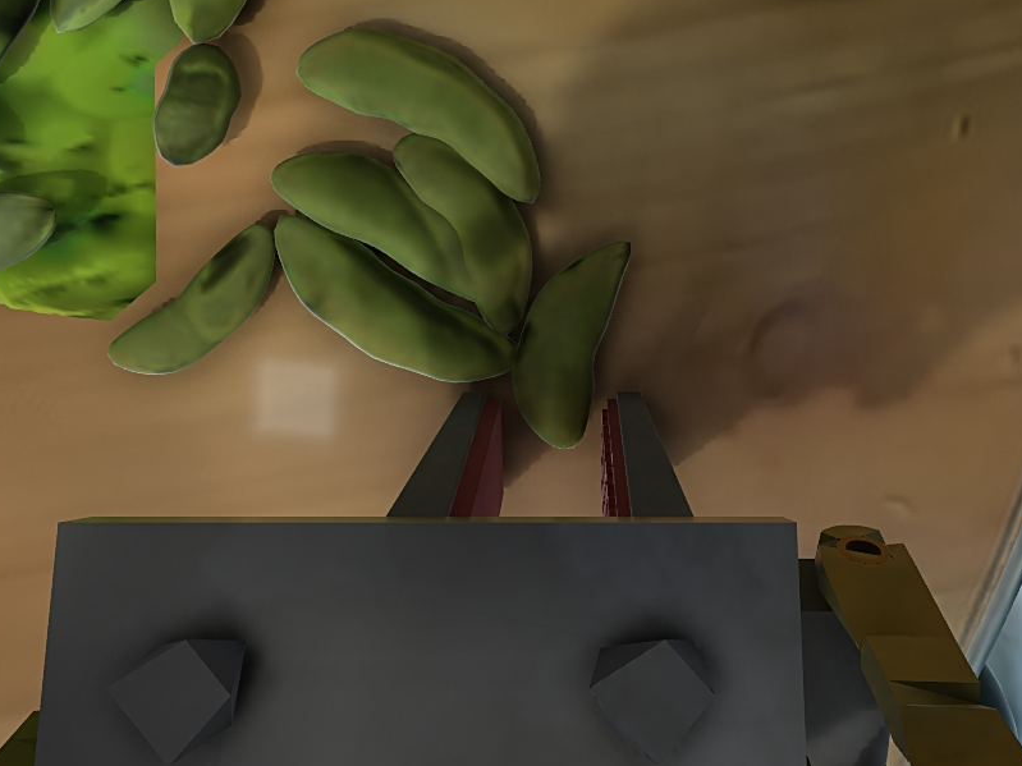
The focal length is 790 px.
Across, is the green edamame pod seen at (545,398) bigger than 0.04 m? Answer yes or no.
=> no
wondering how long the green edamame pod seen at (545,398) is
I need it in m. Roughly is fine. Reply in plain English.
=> My estimate is 0.04 m.
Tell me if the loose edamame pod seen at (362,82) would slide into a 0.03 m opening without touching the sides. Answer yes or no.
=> yes
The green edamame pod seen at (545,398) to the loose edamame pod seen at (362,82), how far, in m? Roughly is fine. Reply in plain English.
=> Somewhere around 0.07 m.
